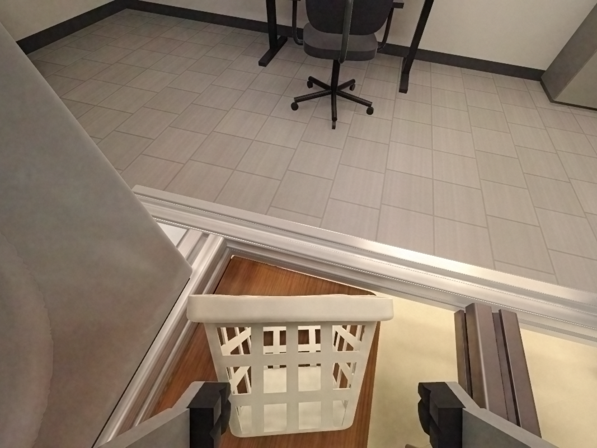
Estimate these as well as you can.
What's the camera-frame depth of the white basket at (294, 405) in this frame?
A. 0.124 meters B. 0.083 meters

A

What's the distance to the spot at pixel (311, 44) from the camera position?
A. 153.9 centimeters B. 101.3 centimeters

A

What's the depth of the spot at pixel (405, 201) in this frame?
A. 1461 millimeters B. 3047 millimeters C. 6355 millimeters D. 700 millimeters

A

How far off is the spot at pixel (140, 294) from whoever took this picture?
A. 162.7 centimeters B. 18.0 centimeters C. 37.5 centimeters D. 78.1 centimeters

B

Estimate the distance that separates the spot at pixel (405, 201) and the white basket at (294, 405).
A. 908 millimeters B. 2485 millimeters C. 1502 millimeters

C

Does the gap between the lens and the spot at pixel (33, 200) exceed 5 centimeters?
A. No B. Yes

B

